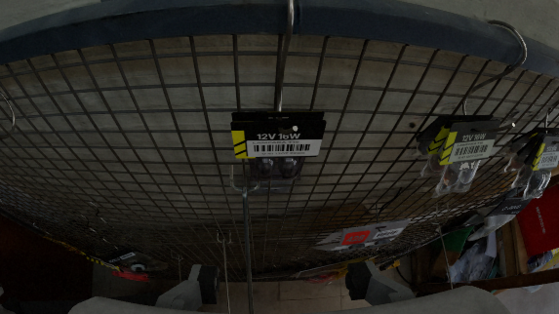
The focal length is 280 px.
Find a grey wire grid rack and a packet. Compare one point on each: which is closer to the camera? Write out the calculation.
Grey wire grid rack: pixel (161, 9), depth ≈ 12.0 cm
Packet: pixel (276, 146), depth ≈ 18.7 cm
Comparison: 12.0 < 18.7
Answer: grey wire grid rack
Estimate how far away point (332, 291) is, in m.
1.352
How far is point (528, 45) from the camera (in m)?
0.127
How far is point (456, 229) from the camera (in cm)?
51.2
